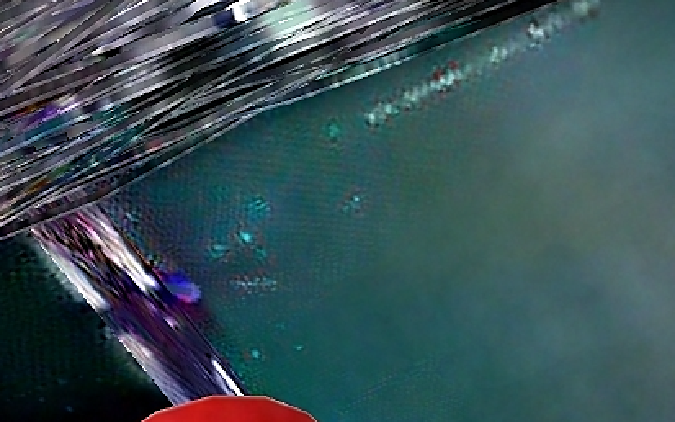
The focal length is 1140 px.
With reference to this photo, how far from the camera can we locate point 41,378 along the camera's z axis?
2.140 ft

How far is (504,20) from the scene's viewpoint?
0.525 m

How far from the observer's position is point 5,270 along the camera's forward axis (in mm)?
615

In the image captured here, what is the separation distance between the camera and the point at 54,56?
0.470m

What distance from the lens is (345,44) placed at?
504 mm

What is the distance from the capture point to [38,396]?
0.659 m

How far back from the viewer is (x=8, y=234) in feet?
1.903
